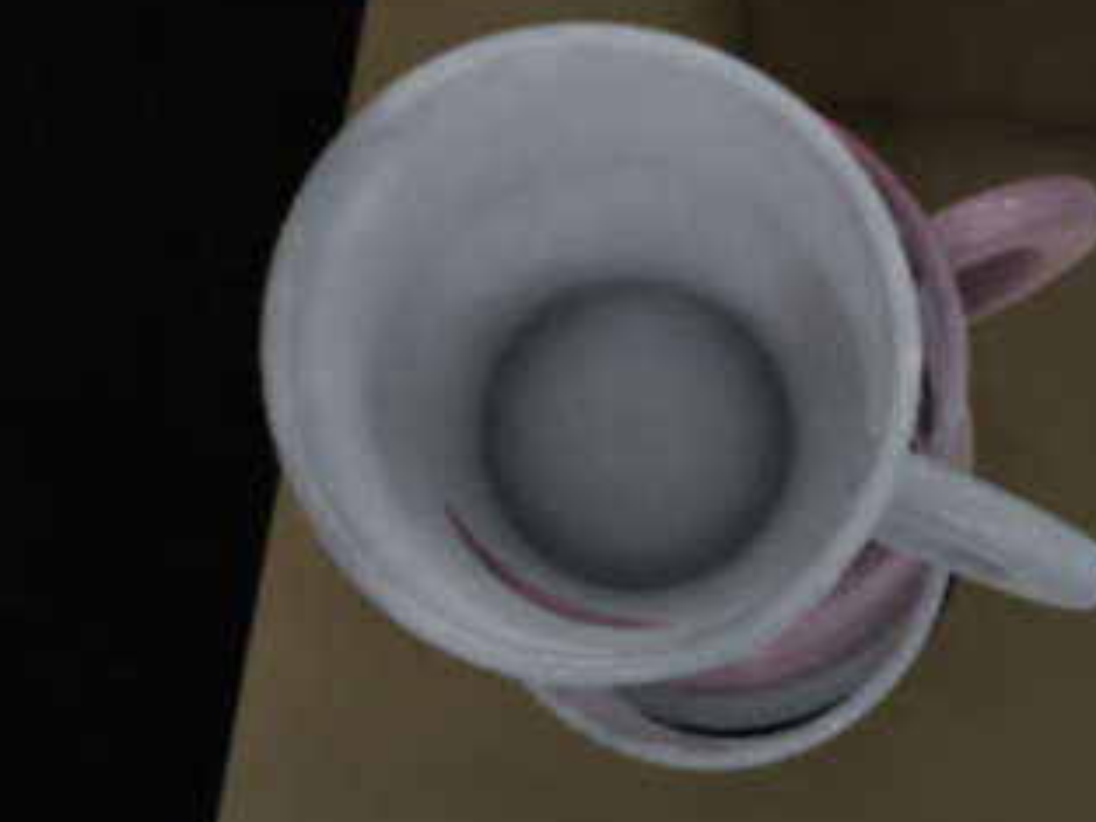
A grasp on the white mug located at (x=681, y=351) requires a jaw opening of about 6.0 centimetres.
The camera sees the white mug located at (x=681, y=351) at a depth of 26.7 centimetres.
